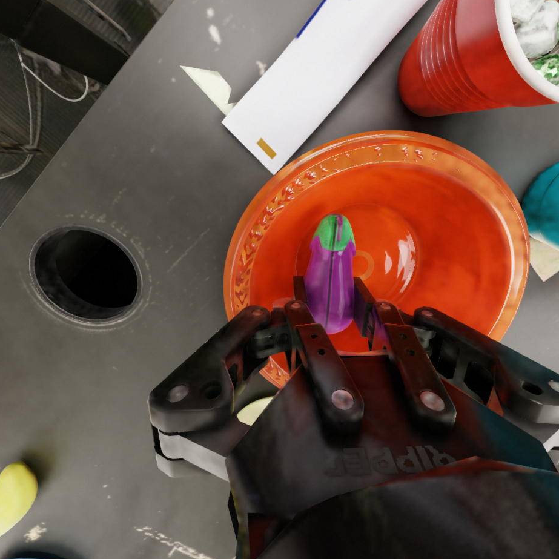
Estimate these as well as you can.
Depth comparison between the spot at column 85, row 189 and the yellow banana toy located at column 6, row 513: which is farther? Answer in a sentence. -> Out of the spot at column 85, row 189 and the yellow banana toy located at column 6, row 513, the one further from the camera is the yellow banana toy located at column 6, row 513.
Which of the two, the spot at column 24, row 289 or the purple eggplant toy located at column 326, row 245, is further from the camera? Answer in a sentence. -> Of the spot at column 24, row 289 and the purple eggplant toy located at column 326, row 245, the one sitting further away is the spot at column 24, row 289.
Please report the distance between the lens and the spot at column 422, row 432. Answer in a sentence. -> The distance between the lens and the spot at column 422, row 432 is 7.0 cm.
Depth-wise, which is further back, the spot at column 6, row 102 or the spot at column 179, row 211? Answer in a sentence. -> When the spot at column 6, row 102 and the spot at column 179, row 211 are compared by camera distance, the farther is the spot at column 6, row 102.
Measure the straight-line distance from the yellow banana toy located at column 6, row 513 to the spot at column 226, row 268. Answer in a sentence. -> From the yellow banana toy located at column 6, row 513 to the spot at column 226, row 268 it is 31.9 cm.
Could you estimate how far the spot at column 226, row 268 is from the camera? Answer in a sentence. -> From where the picture was taken, the spot at column 226, row 268 is about 14.3 cm away.
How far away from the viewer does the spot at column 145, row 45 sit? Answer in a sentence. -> In camera coordinates, the spot at column 145, row 45 has a depth of 13.5 cm.
